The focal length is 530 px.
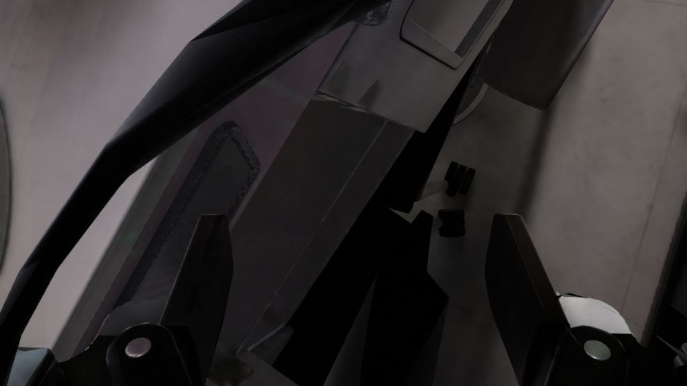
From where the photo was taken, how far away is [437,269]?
3.319 ft

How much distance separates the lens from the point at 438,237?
1.009m

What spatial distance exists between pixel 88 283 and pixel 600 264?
0.938 meters

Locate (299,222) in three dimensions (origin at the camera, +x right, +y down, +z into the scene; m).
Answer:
(-0.036, 0.024, 0.427)

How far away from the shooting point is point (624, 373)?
92 millimetres

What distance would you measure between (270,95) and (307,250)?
0.361 metres

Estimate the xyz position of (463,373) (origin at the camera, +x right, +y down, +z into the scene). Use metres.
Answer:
(0.229, 0.344, 1.004)

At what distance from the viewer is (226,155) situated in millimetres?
190

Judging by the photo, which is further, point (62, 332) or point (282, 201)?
point (282, 201)

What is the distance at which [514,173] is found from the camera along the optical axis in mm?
965

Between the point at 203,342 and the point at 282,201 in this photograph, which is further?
the point at 282,201

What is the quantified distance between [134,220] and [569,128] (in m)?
0.912

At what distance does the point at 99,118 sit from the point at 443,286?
91.5cm

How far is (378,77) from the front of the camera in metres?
0.288

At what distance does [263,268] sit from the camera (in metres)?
0.438

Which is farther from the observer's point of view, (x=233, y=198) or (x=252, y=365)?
(x=252, y=365)

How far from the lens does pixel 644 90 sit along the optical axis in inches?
35.42

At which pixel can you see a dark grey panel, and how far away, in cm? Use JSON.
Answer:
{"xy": [269, 346], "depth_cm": 50.6}
